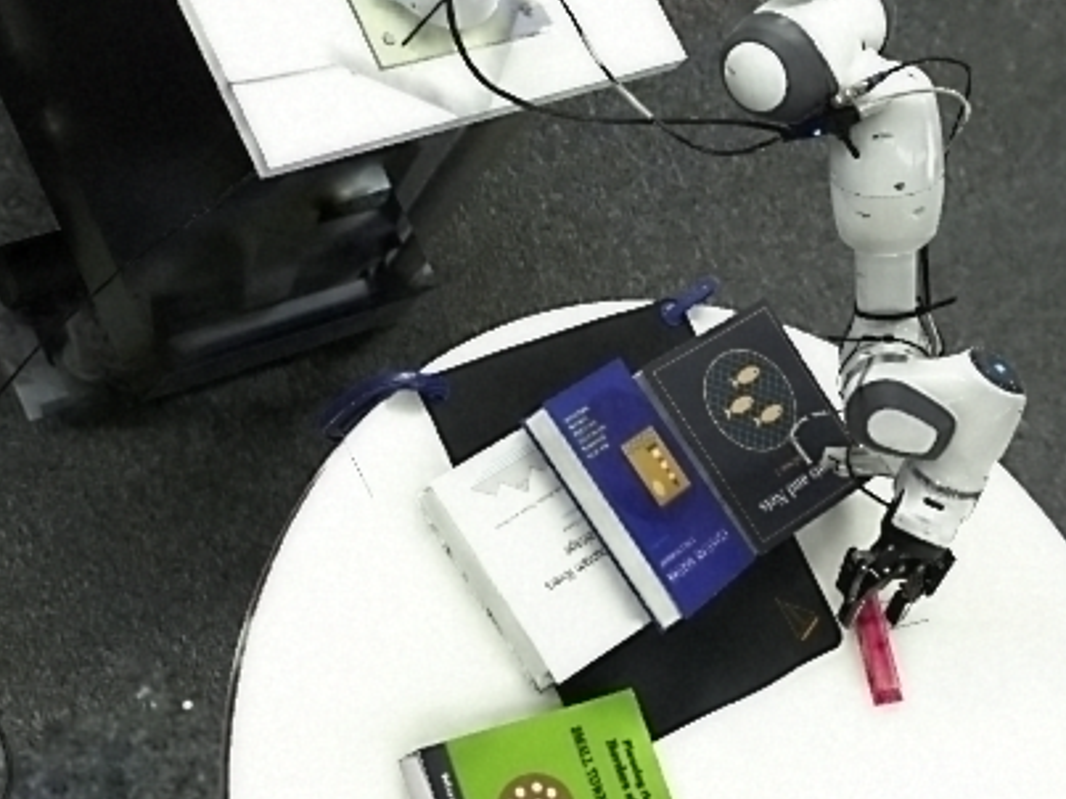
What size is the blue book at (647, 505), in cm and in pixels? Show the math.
Physical size ≈ 26.0 cm
Endpoints: (568, 386), (709, 597)
Size in pixels = sqrt((709 - 568)^2 + (597 - 386)^2) = 254 px
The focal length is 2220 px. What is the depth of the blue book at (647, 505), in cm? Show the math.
Depth = focal length * physical size / size in pixels = 2220 * 26.0 / 254 = 227.2 cm
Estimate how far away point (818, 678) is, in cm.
239.7
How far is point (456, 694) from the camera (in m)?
2.185
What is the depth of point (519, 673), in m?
2.227
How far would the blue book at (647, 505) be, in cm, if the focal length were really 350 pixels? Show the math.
Depth = focal length * physical size / size in pixels = 350 * 26.0 / 254 = 35.8 cm
